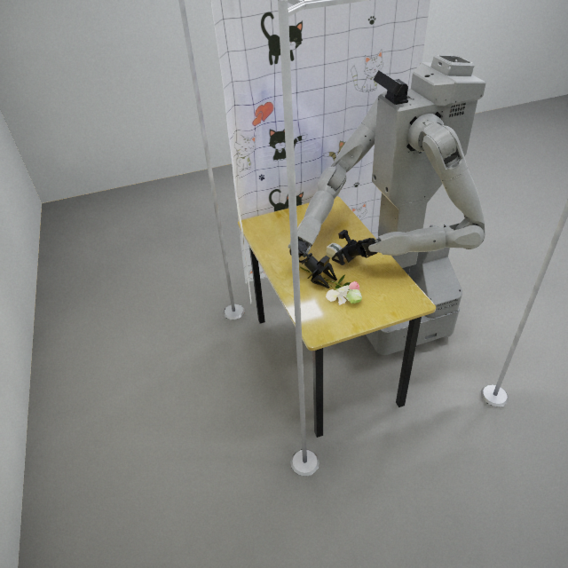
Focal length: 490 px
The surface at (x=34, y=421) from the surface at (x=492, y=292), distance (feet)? It comes to 9 feet.
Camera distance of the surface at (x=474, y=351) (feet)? Roughly 9 feet.
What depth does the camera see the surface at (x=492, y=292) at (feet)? Roughly 10 feet.
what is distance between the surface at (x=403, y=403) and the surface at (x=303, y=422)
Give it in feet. My estimate is 2 feet.
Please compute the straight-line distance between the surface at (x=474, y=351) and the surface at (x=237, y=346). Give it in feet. It comes to 5 feet.
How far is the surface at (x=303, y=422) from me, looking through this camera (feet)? Maybe 7 feet.
